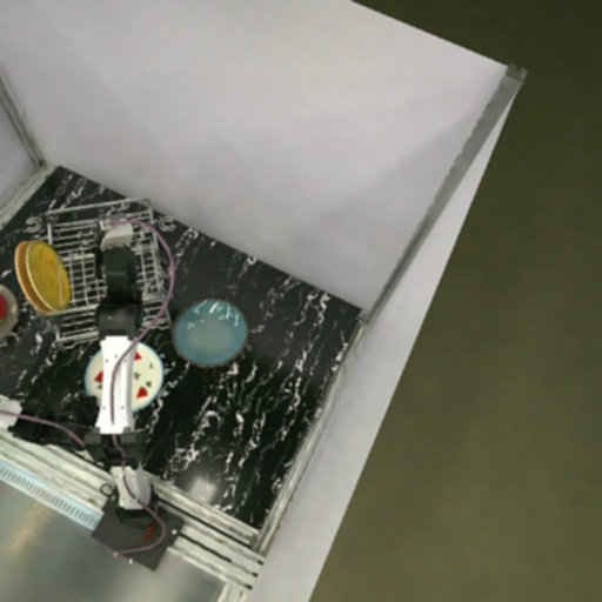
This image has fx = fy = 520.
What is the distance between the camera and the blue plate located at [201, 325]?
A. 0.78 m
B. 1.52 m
B
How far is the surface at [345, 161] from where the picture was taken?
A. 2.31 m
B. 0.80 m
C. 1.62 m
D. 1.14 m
D
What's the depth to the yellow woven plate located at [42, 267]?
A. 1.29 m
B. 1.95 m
A
